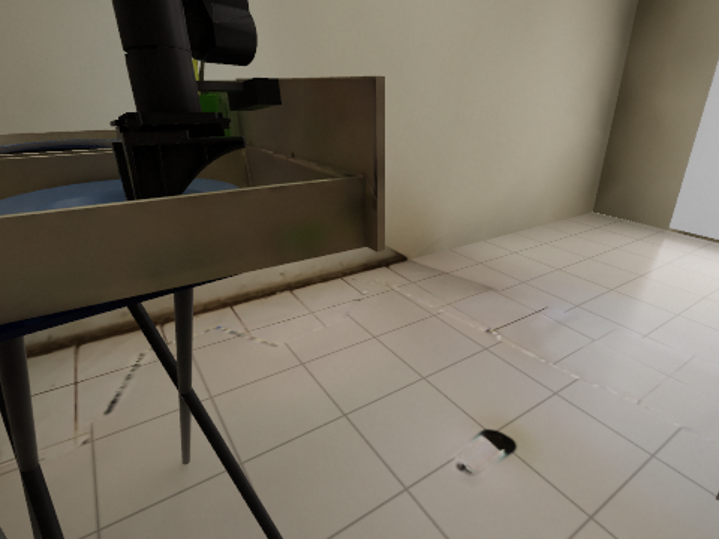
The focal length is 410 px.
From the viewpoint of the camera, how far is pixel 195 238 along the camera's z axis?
15.35 inches

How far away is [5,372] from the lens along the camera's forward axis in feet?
1.541

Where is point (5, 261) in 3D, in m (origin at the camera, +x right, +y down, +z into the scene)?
(-0.260, -0.006, 0.330)

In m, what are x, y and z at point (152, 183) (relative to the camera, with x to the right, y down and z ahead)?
(-0.188, -0.078, 0.394)

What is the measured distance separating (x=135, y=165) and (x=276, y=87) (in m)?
0.154

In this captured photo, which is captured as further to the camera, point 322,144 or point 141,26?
point 322,144

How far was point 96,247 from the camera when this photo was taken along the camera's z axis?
0.355 meters

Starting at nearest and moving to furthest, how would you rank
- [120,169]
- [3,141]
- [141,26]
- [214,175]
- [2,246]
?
[2,246], [141,26], [120,169], [214,175], [3,141]

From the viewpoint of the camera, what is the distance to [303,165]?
54.8 cm

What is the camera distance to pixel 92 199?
0.570 metres

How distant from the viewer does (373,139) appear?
1.403 feet

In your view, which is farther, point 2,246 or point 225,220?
point 225,220

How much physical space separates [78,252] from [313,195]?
203mm

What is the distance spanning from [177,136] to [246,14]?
16.7 centimetres

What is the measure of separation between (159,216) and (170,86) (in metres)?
0.127

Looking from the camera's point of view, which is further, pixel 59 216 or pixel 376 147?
pixel 376 147

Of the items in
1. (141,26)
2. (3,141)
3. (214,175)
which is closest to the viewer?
(141,26)

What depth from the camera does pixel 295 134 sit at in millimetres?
562

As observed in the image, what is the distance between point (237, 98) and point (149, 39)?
10.2 cm

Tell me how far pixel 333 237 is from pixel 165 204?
6.51 inches

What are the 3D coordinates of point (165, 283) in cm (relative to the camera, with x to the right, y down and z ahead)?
(-17.5, 1.3, 39.1)

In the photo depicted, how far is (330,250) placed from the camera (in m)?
0.465

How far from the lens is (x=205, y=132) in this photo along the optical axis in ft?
1.480
